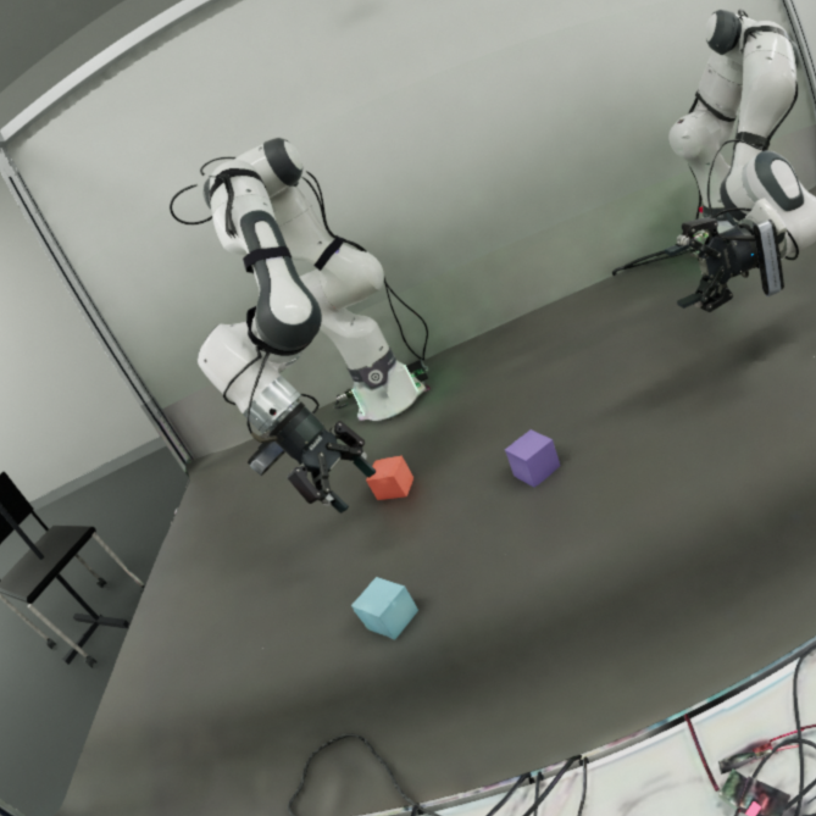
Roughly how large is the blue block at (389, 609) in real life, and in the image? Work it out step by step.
Actual size ≈ 8.1 cm
Endpoints: (364, 590), (407, 624)
Apparent size = √((407 − 364)² + (624 − 590)²) = 55 px
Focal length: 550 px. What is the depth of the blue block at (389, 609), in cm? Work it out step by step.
Distance from the camera = focal length × actual size / apparent size = 550 × 8.1 / 55 = 81.0 cm
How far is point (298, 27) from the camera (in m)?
1.16
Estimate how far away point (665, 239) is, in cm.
137.4
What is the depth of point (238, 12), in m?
1.14
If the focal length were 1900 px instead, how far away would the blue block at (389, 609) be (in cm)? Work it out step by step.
Distance from the camera = focal length × actual size / apparent size = 1900 × 8.1 / 55 = 279.8 cm
